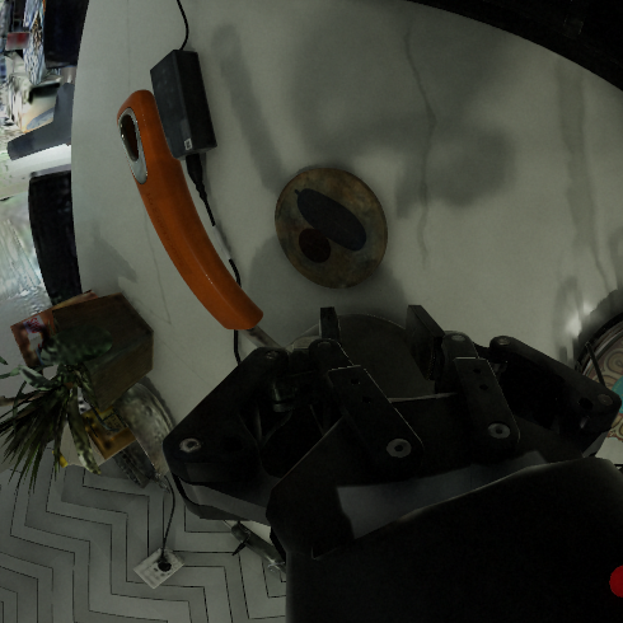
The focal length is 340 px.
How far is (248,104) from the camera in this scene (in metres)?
0.255

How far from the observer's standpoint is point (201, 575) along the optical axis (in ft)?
2.326

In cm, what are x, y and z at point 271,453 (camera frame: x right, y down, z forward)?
(-3.7, 13.4, 30.1)

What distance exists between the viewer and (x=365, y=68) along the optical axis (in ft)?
0.631

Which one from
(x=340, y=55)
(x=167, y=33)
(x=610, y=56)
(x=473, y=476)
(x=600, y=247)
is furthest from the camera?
(x=167, y=33)

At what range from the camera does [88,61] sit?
0.363 metres

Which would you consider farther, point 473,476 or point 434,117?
point 434,117

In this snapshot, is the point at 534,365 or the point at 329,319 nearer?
the point at 534,365

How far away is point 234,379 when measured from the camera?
0.336ft

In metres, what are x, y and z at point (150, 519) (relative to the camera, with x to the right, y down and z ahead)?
(-0.455, 0.610, 0.781)

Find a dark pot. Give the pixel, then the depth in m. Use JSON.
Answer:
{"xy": [229, 303], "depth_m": 0.169}

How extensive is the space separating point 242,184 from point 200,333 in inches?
8.91

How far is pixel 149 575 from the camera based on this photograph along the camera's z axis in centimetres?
65.3

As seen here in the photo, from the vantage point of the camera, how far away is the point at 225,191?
31.2 centimetres

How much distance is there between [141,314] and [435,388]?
530mm

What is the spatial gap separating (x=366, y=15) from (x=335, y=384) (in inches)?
9.47

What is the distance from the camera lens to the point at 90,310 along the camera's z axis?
49.2 centimetres

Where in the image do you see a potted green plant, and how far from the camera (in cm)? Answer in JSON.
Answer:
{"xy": [109, 323], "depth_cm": 49.5}

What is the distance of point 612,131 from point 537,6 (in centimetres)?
8.6
